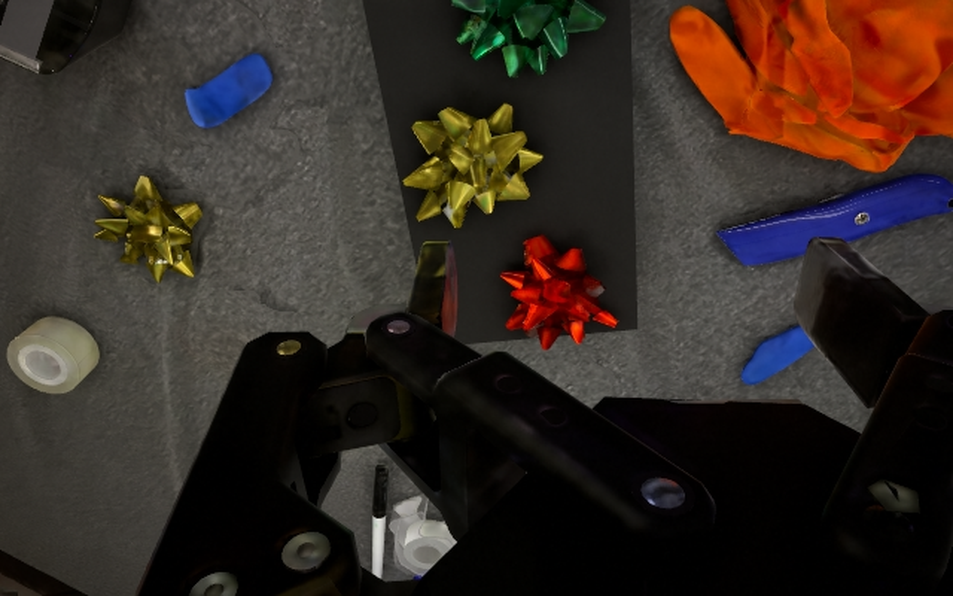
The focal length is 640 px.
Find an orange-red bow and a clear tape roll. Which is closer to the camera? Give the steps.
Orange-red bow: pixel (565, 300), depth ≈ 37.2 cm
Clear tape roll: pixel (63, 350), depth ≈ 46.9 cm
Compare the depths: 37.2 < 46.9
Closer to the camera: orange-red bow
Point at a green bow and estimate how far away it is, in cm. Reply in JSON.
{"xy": [538, 17], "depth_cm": 29.3}
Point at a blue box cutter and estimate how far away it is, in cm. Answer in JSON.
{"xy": [846, 224], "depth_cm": 40.4}
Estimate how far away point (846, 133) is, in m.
0.351
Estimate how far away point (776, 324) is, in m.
0.456
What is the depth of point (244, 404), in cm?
9.6
